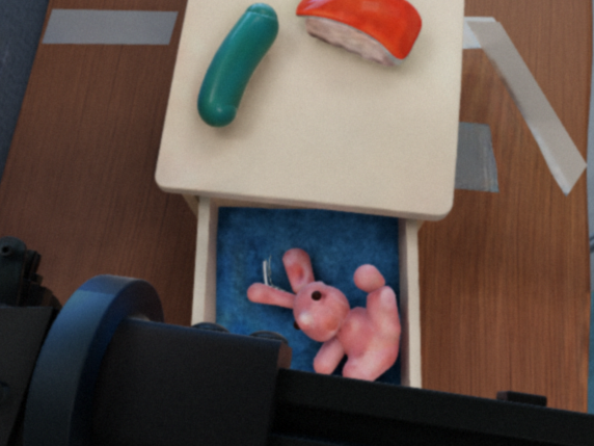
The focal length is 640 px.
Q1. How far is the green cucumber toy located at <240, 68> from where the picture was taken? Roughly is fine.
A1. I'd say 12 inches.

Q2. Say whether pixel <321, 22> is located less than 6.6 inches from the camera that shot this. Write 1 for yes and 0 for no.
A2. 0

Q3. Of pixel <95, 401> and the pink plush toy located at <375, 339>, which sits deeper in the scene?
A3. The pink plush toy located at <375, 339> is further.

Q4. How far from the camera would you say pixel <75, 109> is? Roughly is fine.
A4. Estimated at 18 inches.

Q5. When you look at this picture and think about how far things are from the camera, which would you say is nearer, pixel <272, 181> or pixel <196, 331>?
A5. Pixel <196, 331> is the nearer one.

Q6. Please estimate how far the green cucumber toy located at <240, 68> lies from the pink plush toy located at <375, 339>. Roughly is fine.
A6. It comes to 6 inches.

Q7. What is the depth separation between pixel <533, 415> and pixel <306, 242>, the farther of the two? Roughly is fine.
A7. About 9 inches further away.

